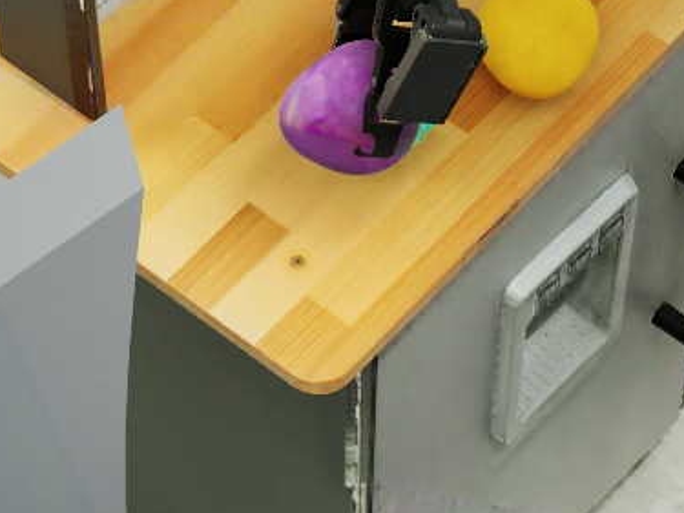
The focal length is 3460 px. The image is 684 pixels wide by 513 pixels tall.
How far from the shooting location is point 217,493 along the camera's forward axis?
2071 mm

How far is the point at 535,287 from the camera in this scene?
1921 mm

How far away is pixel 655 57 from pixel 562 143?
3.05 inches

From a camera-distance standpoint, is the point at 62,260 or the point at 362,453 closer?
the point at 62,260

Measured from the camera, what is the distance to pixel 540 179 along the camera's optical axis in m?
1.830

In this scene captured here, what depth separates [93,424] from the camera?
1.228 meters

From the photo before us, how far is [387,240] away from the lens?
5.916 feet

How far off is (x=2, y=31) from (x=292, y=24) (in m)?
0.158

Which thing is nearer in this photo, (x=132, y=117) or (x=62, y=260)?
(x=62, y=260)

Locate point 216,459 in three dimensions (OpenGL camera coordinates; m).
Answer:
(-0.074, -0.119, -2.037)

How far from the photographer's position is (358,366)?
1766 millimetres

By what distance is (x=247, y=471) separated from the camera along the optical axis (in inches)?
79.45

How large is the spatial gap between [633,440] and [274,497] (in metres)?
0.362

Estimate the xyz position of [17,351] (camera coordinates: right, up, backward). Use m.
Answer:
(-0.112, -0.033, -1.193)

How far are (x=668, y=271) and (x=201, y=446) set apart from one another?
31.6 cm

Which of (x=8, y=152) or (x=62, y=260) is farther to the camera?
(x=8, y=152)

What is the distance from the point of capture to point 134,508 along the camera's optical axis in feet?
7.163
